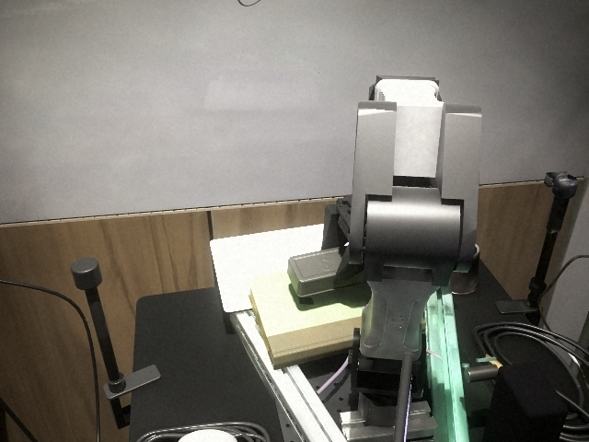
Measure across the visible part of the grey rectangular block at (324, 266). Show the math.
Real span ≈ 5.7 cm
Endpoints: (320, 250), (330, 290)
Span in pixels = √((330 − 320)² + (290 − 250)²) = 41 px
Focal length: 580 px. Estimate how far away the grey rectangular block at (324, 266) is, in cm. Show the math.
Distance = focal length × real span / span in pixels = 580 × 5.7 / 41 = 80.6 cm
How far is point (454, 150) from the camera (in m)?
0.414
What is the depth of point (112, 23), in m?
1.055
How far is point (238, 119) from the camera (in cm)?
119.1
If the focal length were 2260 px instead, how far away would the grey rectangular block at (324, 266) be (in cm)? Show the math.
Distance = focal length × real span / span in pixels = 2260 × 5.7 / 41 = 314.2 cm
